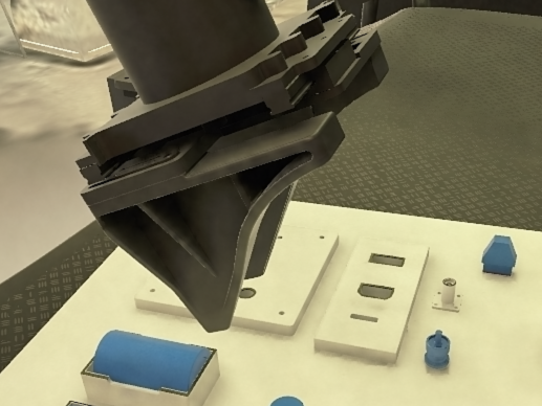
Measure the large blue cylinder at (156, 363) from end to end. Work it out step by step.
Real span ≈ 5.9 cm
Edge pixels: (95, 352), (199, 372)
Apparent span = √((199 - 95)² + (372 - 352)²) = 106 px
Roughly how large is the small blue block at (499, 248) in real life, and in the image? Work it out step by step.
Real span ≈ 2.7 cm
Edge pixels: (496, 274), (502, 235)
Apparent span = √((502 - 496)² + (274 - 235)²) = 39 px
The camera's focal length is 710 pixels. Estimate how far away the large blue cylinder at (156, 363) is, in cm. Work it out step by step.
Distance = focal length · real span / apparent span = 710 · 5.9 / 106 = 39.5 cm
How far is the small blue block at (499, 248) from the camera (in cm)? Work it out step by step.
Distance = focal length · real span / apparent span = 710 · 2.7 / 39 = 49.2 cm
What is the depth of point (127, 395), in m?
0.389
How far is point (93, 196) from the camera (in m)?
0.261
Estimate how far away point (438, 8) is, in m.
0.990
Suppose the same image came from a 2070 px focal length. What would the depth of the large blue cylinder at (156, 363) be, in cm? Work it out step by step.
Distance = focal length · real span / apparent span = 2070 · 5.9 / 106 = 115.2 cm
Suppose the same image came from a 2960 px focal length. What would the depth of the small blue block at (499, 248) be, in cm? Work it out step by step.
Distance = focal length · real span / apparent span = 2960 · 2.7 / 39 = 204.9 cm
